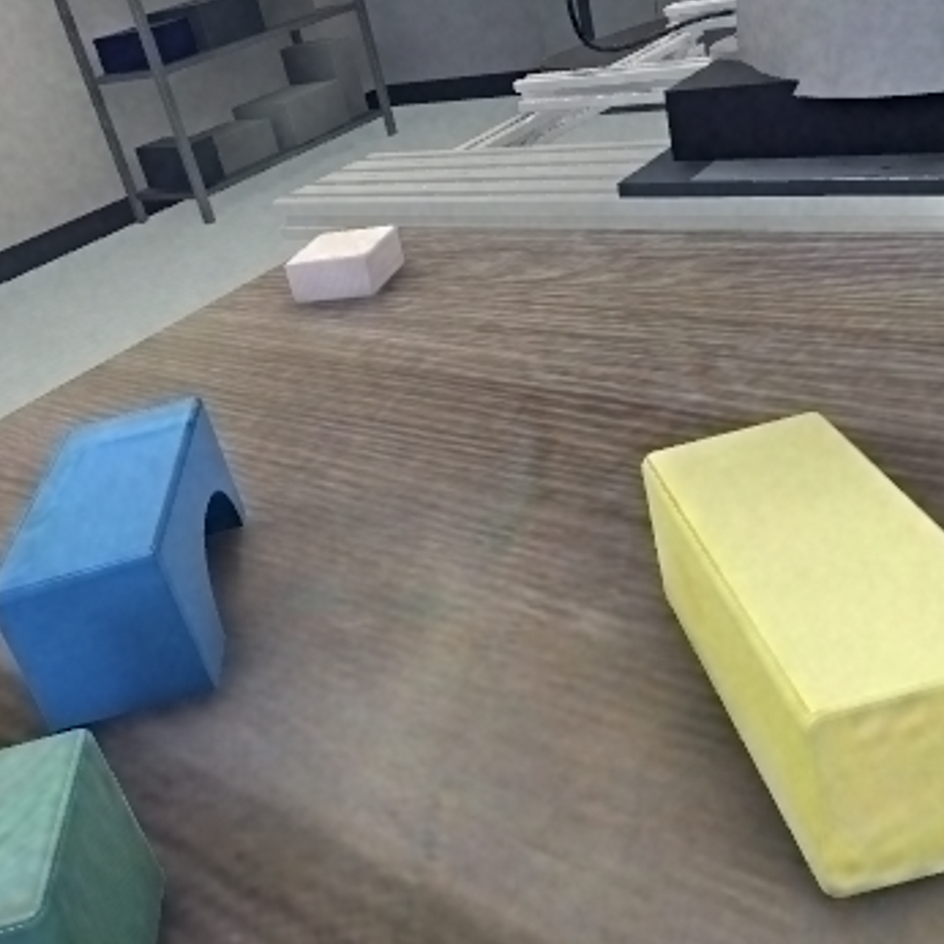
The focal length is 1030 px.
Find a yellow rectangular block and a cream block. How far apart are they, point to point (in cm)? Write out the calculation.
Yellow rectangular block: pixel (838, 691), depth ≈ 10.9 cm
Cream block: pixel (372, 260), depth ≈ 34.2 cm
Offset in the image plane ≈ 10.1 cm
Depth offset = 34.2 − 10.9 = 23.3 cm
Distance = √(offset in the image plane² + depth offset²) = √(10.1² + 23.3²) = 25.4 cm
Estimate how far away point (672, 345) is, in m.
0.26
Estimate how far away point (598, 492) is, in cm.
20.9
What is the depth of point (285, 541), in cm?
21.9
